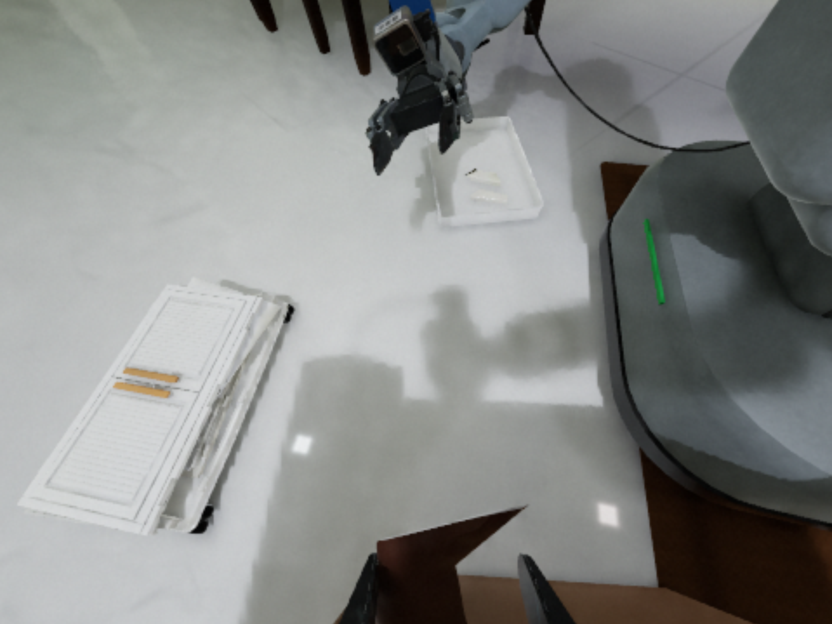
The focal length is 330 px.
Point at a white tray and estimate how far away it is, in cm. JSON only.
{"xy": [450, 171], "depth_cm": 96.0}
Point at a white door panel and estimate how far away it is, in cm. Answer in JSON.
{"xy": [205, 329], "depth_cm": 58.9}
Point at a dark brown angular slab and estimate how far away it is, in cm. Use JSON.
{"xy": [410, 558], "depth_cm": 6.5}
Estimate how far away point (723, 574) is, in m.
0.472
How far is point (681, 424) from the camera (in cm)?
42.2
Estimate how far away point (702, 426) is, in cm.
39.4
